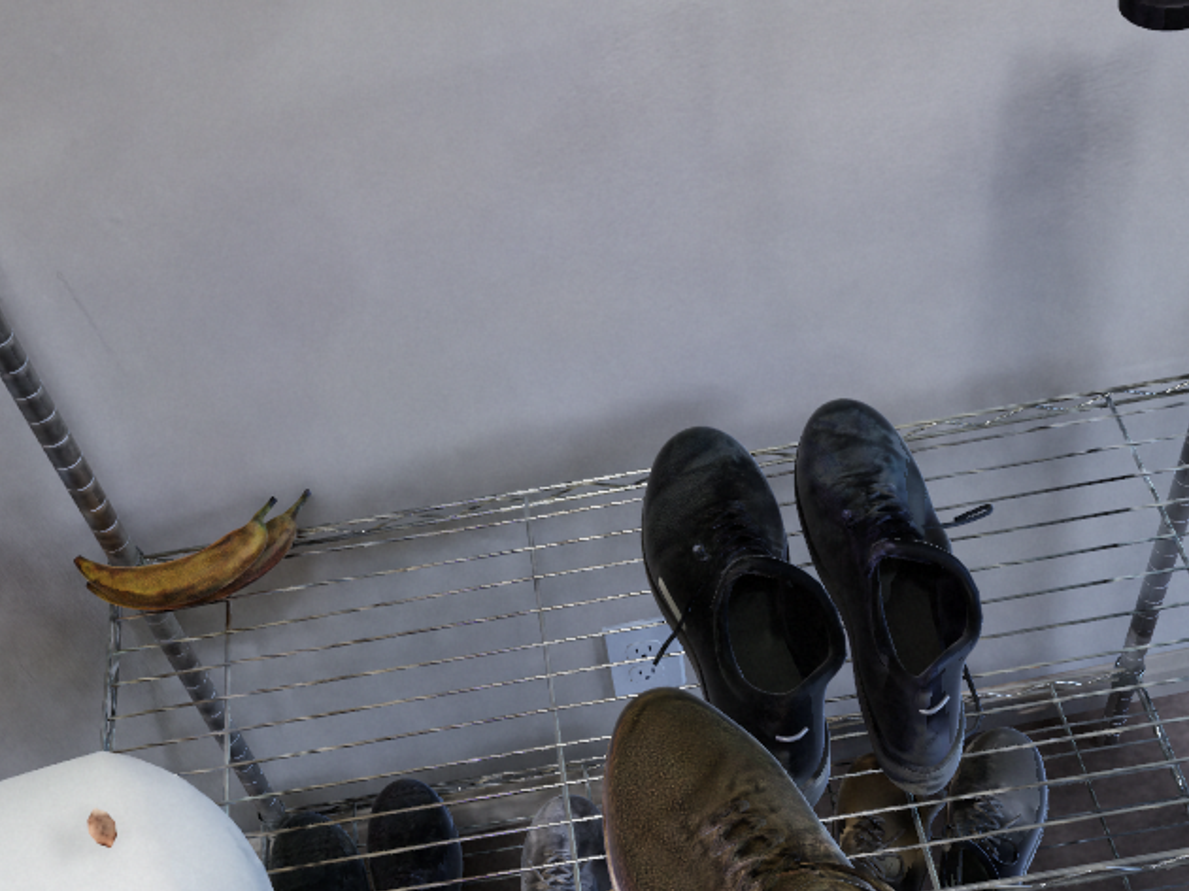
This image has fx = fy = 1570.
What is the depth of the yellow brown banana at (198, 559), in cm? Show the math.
True span: about 13.1 cm
Edges: (100, 589), (267, 538)
Span in the image = sqrt((267 - 100)^2 + (589 - 538)^2) = 175 px
Distance from the camera = focal length * true span / span in the image = 1570 * 13.1 / 175 = 117.5 cm
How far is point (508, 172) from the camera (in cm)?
106.5
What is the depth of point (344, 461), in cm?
125.9
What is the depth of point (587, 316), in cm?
117.9
